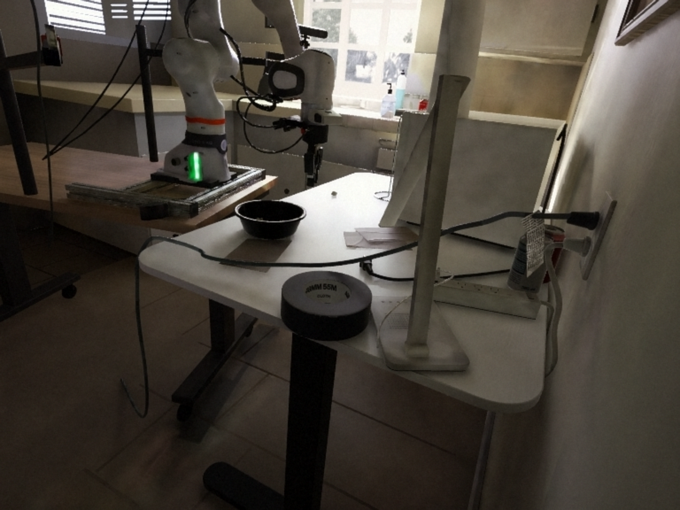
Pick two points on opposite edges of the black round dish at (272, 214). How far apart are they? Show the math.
True size ≈ 14.7 cm
Edges: (240, 219), (300, 219)
Size in pixels = 300 - 240 = 60 px
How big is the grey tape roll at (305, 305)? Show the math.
True size ≈ 14.4 cm
Edges: (280, 305), (370, 305)
Size in pixels = 370 - 280 = 90 px
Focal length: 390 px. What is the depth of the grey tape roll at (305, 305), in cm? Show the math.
Distance from the camera = focal length · true size / size in pixels = 390 · 14.4 / 90 = 62.4 cm
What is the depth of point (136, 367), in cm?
156.4
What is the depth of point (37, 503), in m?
1.062
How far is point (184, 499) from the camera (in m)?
1.107
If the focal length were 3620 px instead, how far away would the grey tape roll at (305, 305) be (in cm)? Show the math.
Distance from the camera = focal length · true size / size in pixels = 3620 · 14.4 / 90 = 579.2 cm
